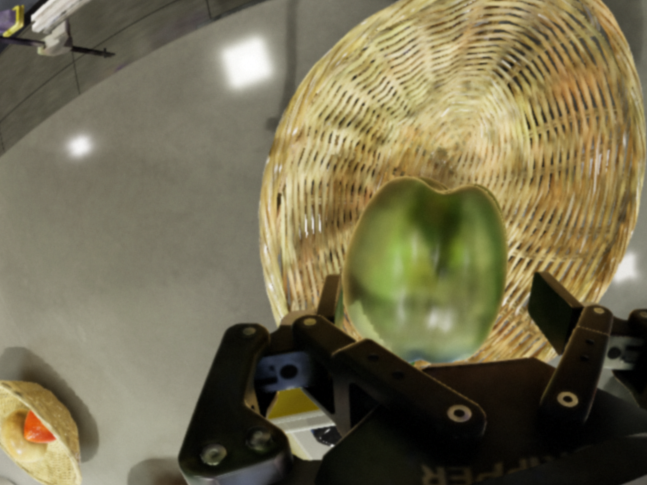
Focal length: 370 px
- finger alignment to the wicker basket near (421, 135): Left by 0 cm, up by 6 cm.
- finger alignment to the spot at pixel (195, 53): Left by 13 cm, up by 12 cm.
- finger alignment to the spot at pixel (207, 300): Left by 14 cm, down by 4 cm.
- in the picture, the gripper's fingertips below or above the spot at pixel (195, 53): Below.
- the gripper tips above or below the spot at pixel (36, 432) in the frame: Above.
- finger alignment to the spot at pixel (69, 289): Left by 28 cm, down by 4 cm.
